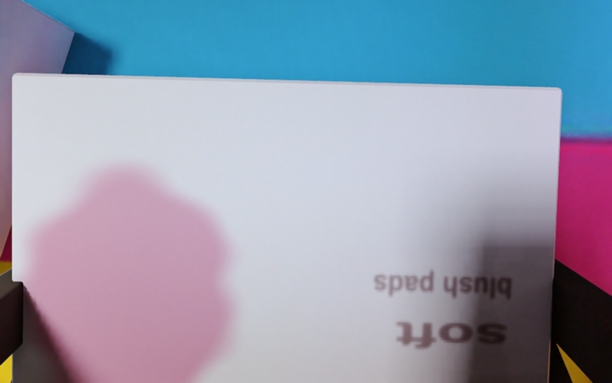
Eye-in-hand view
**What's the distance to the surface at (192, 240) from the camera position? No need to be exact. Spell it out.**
Seven centimetres.

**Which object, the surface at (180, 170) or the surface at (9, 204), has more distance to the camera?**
The surface at (9, 204).

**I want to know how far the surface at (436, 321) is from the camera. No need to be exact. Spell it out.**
Seven centimetres.

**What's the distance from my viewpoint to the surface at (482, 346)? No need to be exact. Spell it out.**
Seven centimetres.

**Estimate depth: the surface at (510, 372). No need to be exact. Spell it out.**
Seven centimetres.

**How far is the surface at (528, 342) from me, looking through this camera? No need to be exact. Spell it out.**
Seven centimetres.

